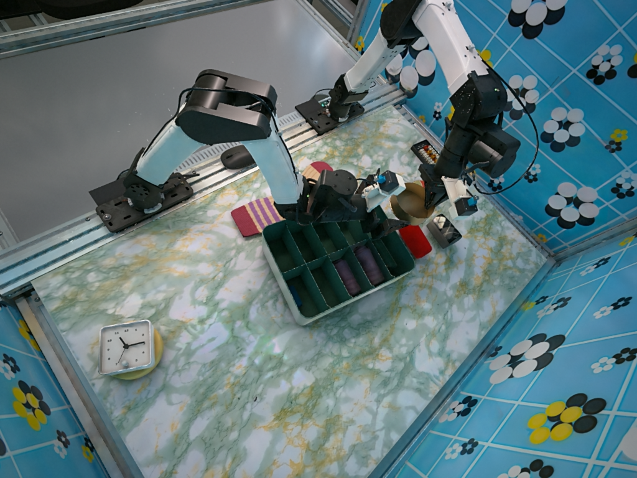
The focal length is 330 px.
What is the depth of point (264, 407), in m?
0.65
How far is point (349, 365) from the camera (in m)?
0.73
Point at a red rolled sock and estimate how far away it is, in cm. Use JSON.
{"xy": [418, 241], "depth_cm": 85.4}
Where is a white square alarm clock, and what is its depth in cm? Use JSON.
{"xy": [127, 348], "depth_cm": 57.9}
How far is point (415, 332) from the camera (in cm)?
79.7
